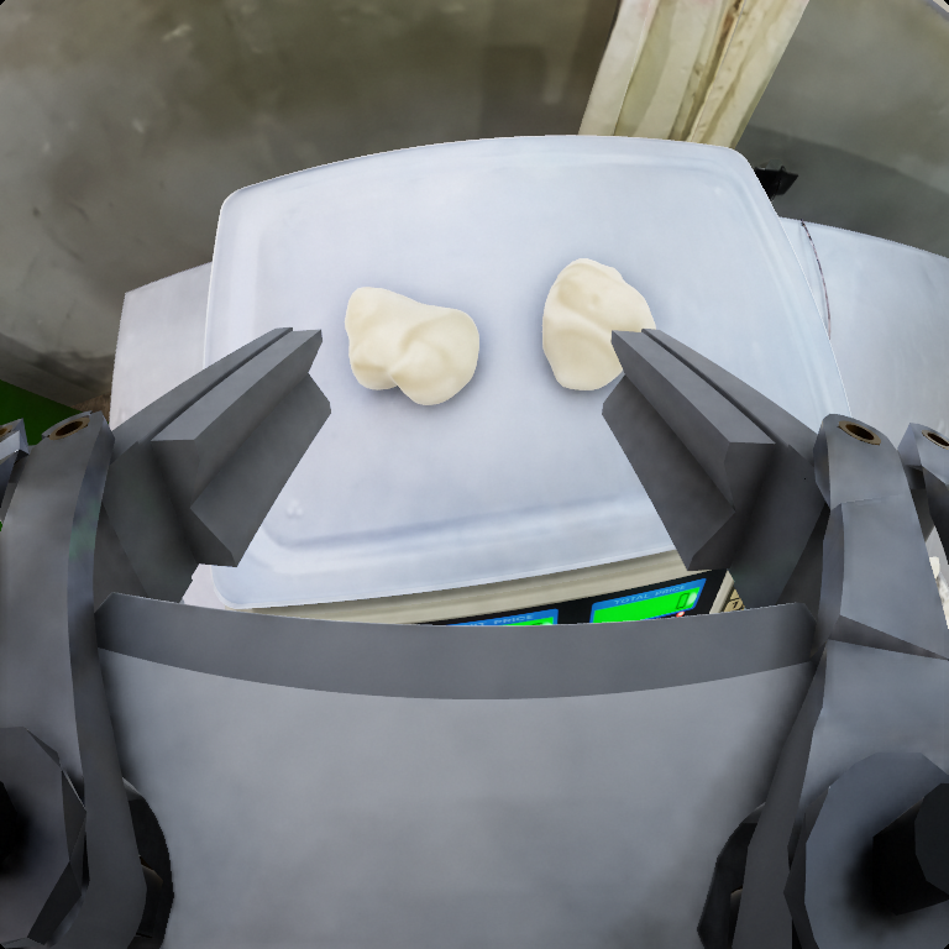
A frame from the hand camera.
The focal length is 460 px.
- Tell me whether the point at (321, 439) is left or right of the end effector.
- Left.
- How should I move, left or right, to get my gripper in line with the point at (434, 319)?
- Left.
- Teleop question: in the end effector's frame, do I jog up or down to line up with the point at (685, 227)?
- Up.
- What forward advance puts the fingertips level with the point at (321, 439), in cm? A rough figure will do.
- Around 6 cm.
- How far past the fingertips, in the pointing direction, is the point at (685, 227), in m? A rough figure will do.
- Around 0.14 m.
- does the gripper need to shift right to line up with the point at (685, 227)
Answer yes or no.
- Yes.
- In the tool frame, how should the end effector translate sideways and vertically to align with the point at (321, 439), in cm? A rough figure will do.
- Left by 6 cm / down by 5 cm.
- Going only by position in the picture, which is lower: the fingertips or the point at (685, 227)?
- The fingertips.
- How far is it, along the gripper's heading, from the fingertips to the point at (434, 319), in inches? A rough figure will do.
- Around 3 in.
